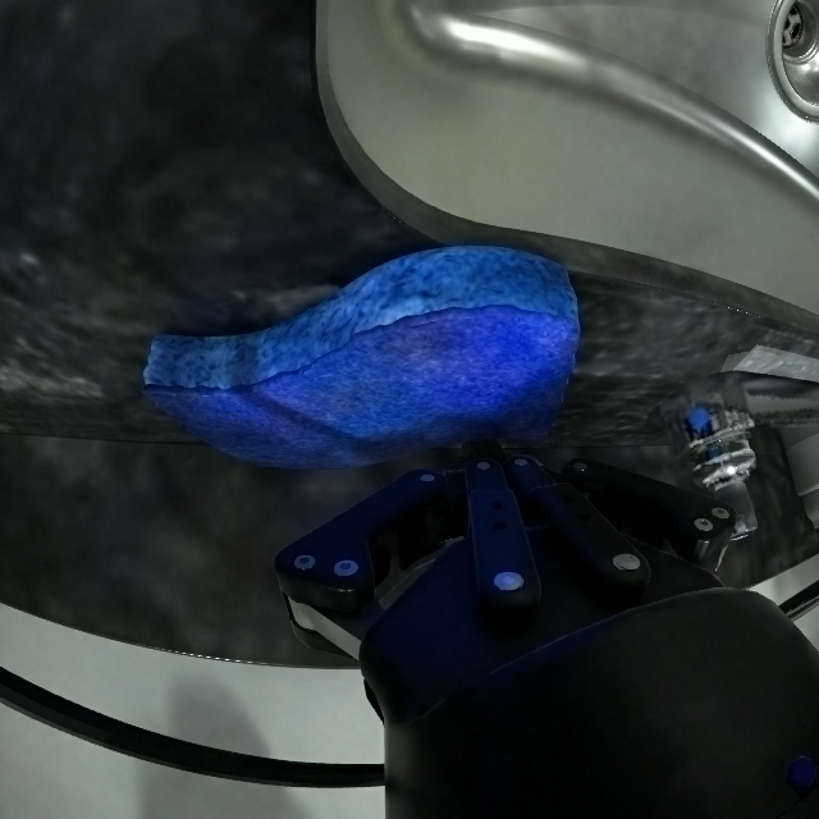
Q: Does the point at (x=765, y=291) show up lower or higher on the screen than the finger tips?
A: The point at (x=765, y=291) is higher in the photo.
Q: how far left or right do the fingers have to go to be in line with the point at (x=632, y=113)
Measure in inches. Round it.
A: Should be 3 in right.
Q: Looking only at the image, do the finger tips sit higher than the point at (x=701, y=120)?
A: No.
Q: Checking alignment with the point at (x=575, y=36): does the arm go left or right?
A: Right!
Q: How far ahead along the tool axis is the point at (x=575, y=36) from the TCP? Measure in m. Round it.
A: That'd be 0.01 m.
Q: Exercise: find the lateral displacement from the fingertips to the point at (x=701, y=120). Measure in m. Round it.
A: Looks like 0.14 m right.
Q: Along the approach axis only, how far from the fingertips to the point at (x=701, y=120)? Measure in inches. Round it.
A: 1 in forward.
